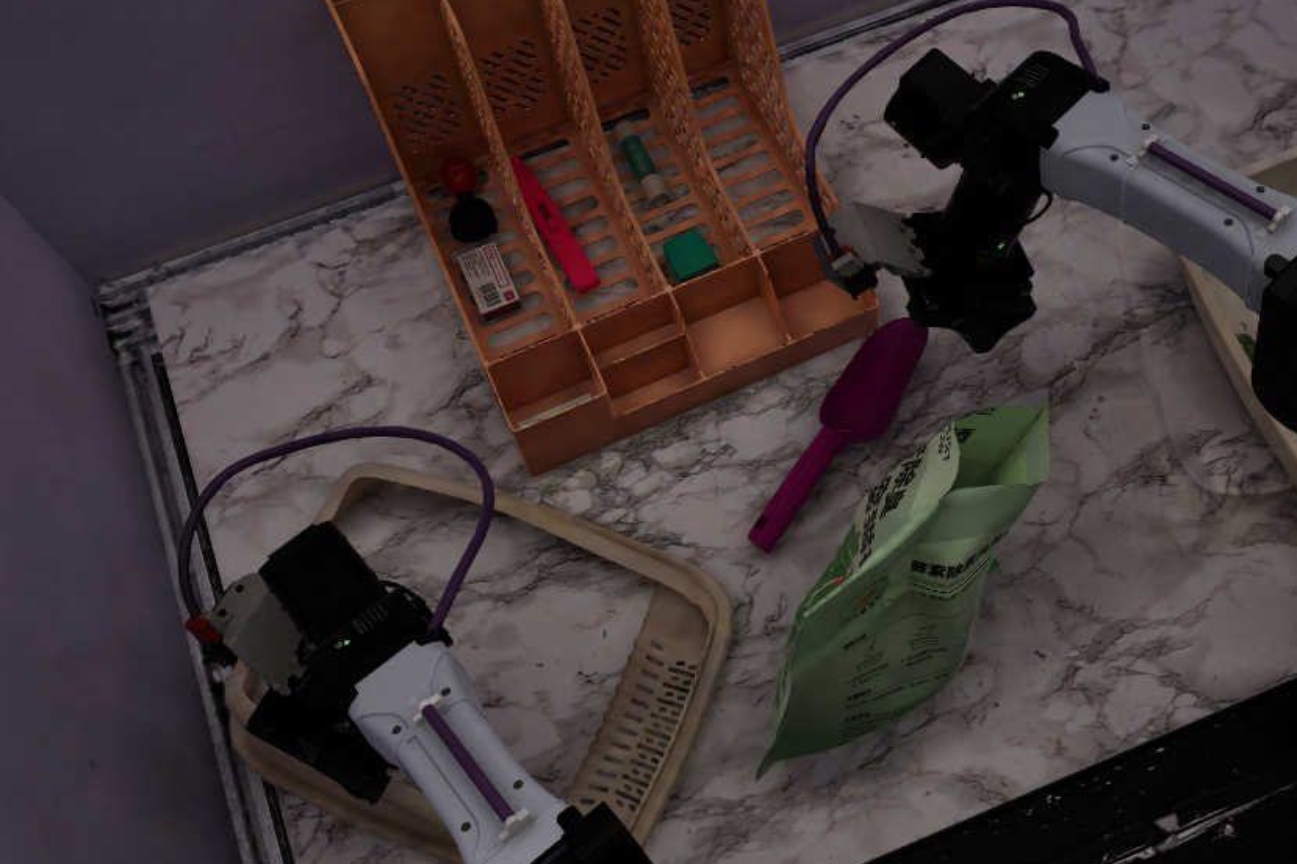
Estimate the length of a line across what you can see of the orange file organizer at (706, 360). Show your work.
True span ≈ 35.2 cm
Opposite edges: (427, 235), (783, 83)
Span in pixels = √((783 - 427)² + (235 - 83)²) = 387 px
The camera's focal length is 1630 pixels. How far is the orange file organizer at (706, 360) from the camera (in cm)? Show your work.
Distance from the camera = focal length × true span / span in pixels = 1630 × 35.2 / 387 = 148.3 cm
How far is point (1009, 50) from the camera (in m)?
1.556
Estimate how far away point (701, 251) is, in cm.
143.3
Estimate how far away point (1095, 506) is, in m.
1.342
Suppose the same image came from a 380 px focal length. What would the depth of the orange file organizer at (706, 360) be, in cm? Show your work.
Distance from the camera = focal length × true span / span in pixels = 380 × 35.2 / 387 = 34.6 cm
